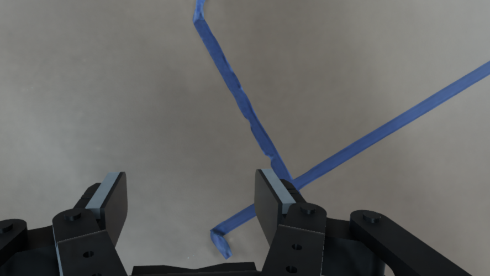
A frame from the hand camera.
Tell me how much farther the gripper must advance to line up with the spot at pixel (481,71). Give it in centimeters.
11.6
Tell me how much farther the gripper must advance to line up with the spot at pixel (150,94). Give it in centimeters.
10.4
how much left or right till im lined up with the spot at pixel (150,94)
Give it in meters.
left 0.029
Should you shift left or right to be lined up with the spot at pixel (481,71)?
right
